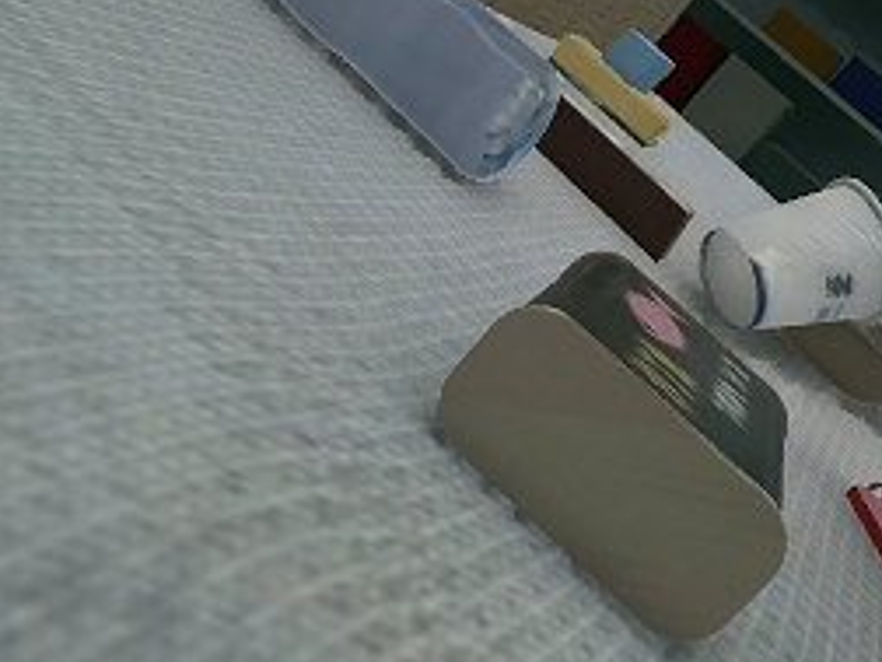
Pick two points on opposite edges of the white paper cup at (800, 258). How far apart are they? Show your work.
Real size ≈ 6.3 cm
Endpoints: (799, 200), (803, 325)
Apparent size = sqrt((803 - 799)^2 + (325 - 200)^2) = 125 px
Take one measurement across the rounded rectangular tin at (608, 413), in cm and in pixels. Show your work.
Real size ≈ 8.2 cm
Endpoints: (503, 315), (777, 570)
Apparent size = sqrt((777 - 503)^2 + (570 - 315)^2) = 374 px
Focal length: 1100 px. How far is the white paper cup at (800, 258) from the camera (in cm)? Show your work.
Depth = focal length * real size / apparent size = 1100 * 6.3 / 125 = 55.4 cm
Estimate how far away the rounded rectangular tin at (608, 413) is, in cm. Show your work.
Depth = focal length * real size / apparent size = 1100 * 8.2 / 374 = 24.1 cm
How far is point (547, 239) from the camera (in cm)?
46.3
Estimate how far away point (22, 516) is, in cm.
15.2
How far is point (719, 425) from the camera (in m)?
0.264
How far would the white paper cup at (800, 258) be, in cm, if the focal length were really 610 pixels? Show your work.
Depth = focal length * real size / apparent size = 610 * 6.3 / 125 = 30.7 cm
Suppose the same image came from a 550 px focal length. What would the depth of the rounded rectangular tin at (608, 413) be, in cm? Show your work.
Depth = focal length * real size / apparent size = 550 * 8.2 / 374 = 12.1 cm
